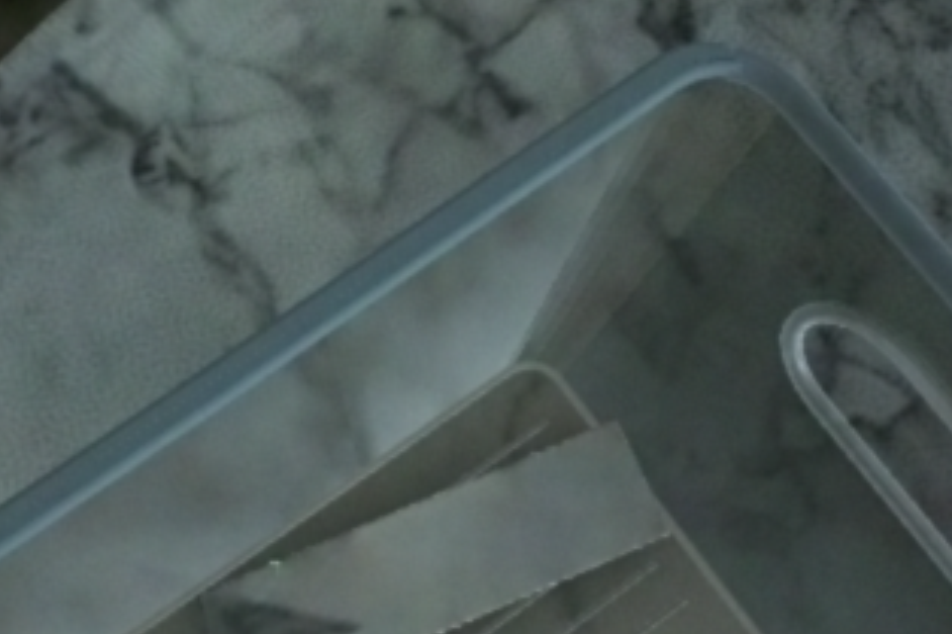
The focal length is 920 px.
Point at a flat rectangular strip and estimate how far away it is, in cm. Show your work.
Location: (389, 605)
Edge pixels: (405, 506), (457, 627)
Apparent size = √((457 - 405)² + (627 - 506)²) = 132 px
True size ≈ 2.7 cm
Depth = focal length × true size / apparent size = 920 × 2.7 / 132 = 18.8 cm
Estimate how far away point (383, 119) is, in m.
0.236
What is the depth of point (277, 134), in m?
0.235
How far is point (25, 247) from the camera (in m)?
0.229
